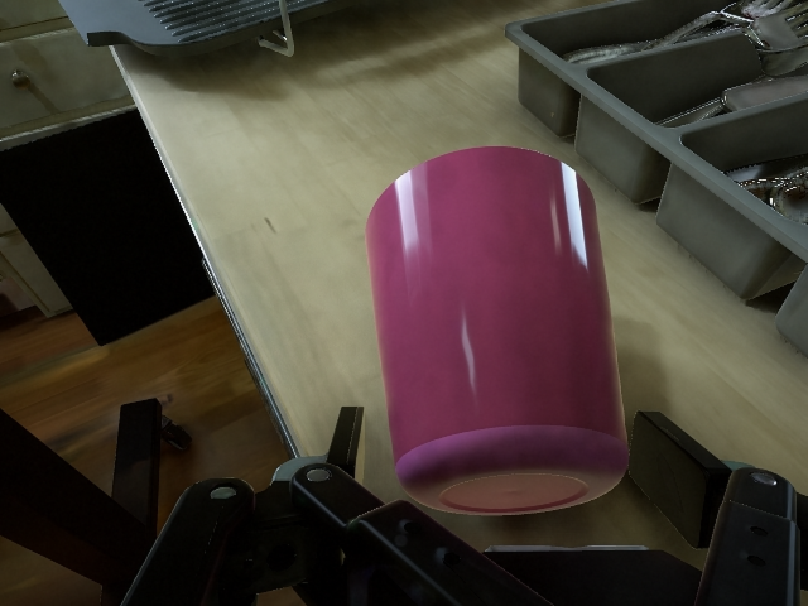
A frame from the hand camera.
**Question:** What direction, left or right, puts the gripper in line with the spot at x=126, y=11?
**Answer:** left

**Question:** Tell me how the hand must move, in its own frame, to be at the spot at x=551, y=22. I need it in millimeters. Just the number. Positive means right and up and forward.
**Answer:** [56, 164, 150]

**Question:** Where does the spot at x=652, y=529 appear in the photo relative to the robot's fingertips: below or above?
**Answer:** below

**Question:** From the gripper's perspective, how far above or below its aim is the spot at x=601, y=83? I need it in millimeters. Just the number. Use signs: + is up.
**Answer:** 125

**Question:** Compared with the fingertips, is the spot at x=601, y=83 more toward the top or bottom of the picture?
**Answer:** top

